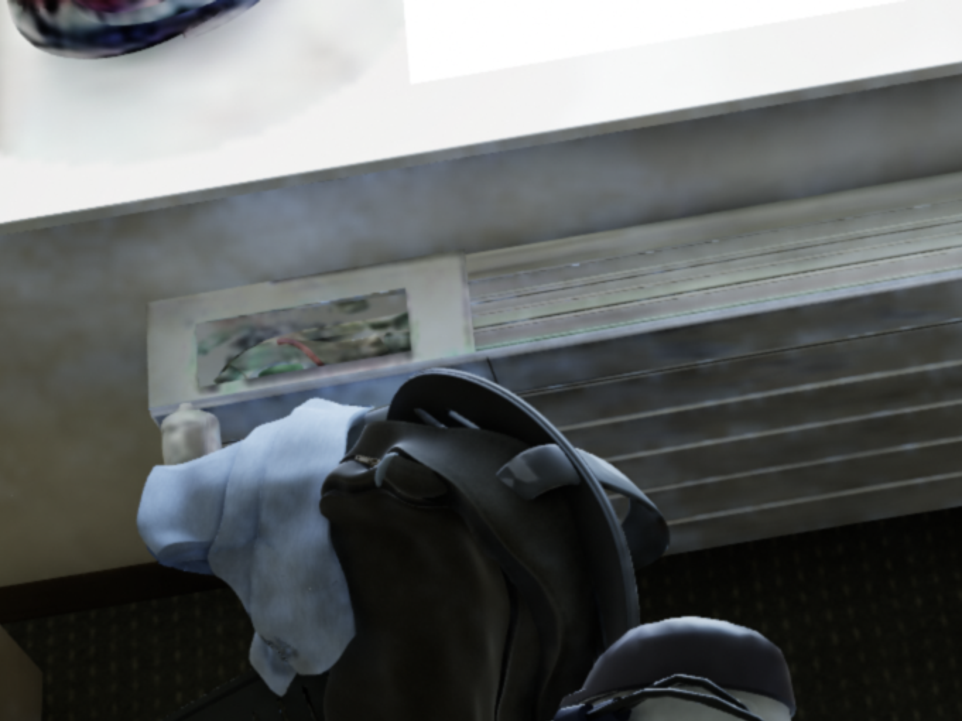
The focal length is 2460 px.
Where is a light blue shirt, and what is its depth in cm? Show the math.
Location: (243, 530)
Opposite edges: (139, 534), (334, 550)
Size in pixels = √((334 − 139)² + (550 − 534)²) = 196 px
Actual size ≈ 17.2 cm
Depth = focal length × actual size / size in pixels = 2460 × 17.2 / 196 = 215.9 cm
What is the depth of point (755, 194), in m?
2.352
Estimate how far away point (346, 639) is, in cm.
212.7
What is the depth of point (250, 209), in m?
2.273
